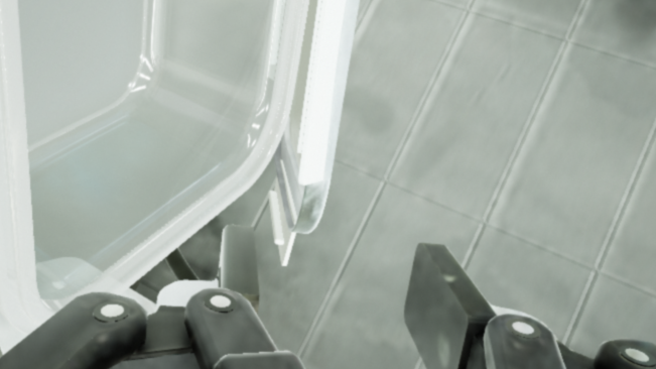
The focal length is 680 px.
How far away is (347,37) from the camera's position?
18.7 cm

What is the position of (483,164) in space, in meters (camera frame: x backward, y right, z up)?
(-0.326, 0.071, 0.009)

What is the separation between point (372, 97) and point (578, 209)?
0.352 ft

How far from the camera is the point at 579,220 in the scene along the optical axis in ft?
1.024

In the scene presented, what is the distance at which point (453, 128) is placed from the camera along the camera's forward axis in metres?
0.333

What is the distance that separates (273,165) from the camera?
345 millimetres

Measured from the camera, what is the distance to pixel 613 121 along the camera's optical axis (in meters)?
0.321

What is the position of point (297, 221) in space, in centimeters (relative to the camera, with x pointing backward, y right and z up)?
(-20.9, -0.9, -1.1)

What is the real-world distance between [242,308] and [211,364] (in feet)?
0.056

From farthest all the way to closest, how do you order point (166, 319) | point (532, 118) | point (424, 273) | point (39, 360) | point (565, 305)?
point (532, 118) > point (565, 305) > point (424, 273) > point (166, 319) > point (39, 360)

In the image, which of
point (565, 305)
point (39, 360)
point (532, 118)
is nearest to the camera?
point (39, 360)

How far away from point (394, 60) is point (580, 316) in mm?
145

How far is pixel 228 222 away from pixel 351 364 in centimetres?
9.0

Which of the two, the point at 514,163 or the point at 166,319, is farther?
the point at 514,163

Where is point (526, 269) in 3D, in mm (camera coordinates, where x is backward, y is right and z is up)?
(-311, 86, -37)

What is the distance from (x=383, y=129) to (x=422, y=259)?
17.9 centimetres

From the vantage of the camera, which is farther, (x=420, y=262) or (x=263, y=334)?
(x=420, y=262)

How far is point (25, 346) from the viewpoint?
99 mm

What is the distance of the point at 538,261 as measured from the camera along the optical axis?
0.311m

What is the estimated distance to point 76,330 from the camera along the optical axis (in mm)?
106

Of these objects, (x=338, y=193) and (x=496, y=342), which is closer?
(x=496, y=342)

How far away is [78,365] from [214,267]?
0.787 ft

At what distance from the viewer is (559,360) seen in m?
0.121
